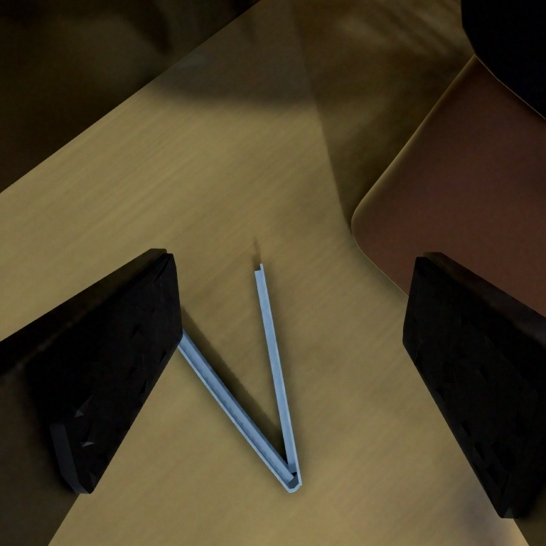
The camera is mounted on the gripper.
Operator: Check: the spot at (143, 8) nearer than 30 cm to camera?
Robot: Yes.
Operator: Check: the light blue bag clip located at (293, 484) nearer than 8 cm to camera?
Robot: No.
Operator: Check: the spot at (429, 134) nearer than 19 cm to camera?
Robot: Yes.
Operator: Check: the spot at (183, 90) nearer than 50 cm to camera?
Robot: Yes.
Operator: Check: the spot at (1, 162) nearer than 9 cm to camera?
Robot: No.
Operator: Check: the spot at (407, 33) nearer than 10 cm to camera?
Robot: No.
